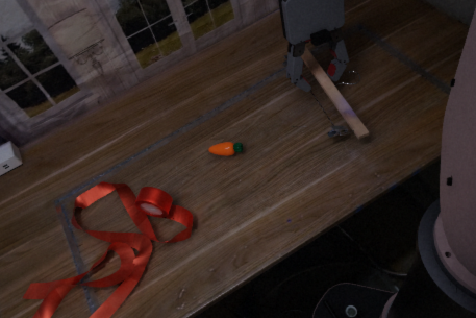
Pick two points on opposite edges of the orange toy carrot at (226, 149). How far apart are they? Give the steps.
Real size: about 9.0 cm
Edges: (209, 149), (242, 149)
Size in pixels = 242 - 209 = 33 px
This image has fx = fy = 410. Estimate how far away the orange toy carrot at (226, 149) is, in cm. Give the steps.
Distance from the camera = focal length * real size / size in pixels = 410 * 9.0 / 33 = 111.8 cm
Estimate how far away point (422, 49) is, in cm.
118.8
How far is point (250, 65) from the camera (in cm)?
128.4
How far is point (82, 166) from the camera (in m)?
1.179
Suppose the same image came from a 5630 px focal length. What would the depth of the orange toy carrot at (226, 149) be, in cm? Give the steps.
Distance from the camera = focal length * real size / size in pixels = 5630 * 9.0 / 33 = 1535.5 cm
